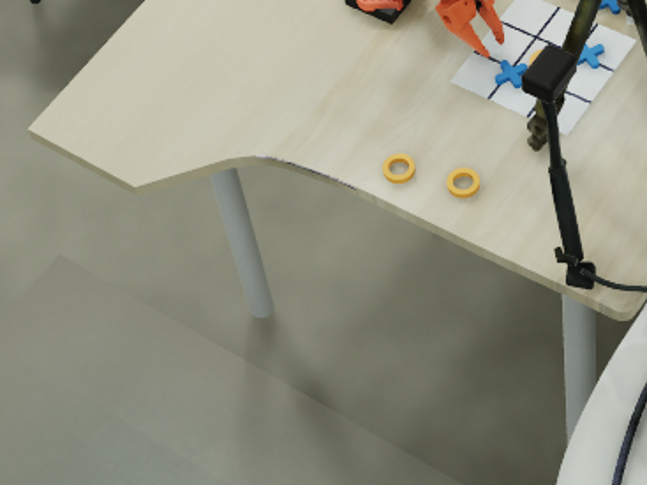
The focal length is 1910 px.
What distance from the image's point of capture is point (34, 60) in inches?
143.77

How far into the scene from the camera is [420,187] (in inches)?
97.11

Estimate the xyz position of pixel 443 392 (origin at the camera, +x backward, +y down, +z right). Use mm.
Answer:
(-3142, 247, 198)

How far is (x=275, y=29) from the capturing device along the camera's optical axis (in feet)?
8.68

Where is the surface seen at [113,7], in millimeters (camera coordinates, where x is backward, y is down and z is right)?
(-3701, -454, -406)

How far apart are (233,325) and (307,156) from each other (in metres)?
0.80

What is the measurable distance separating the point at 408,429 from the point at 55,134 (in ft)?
2.80

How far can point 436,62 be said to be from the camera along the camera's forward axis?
2.58m

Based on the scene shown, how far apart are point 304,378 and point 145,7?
0.78 m

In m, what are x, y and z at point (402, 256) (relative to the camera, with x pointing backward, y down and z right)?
(-3.300, 0.024, 0.137)

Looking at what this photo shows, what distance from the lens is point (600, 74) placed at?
99.54 inches

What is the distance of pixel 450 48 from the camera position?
2.59 m

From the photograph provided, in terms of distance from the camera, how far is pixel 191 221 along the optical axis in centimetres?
339.7

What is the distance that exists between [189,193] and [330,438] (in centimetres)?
57.4

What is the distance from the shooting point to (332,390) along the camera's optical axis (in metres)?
3.17

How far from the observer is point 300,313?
326.2 centimetres

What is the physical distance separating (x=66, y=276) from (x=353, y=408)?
0.59 m
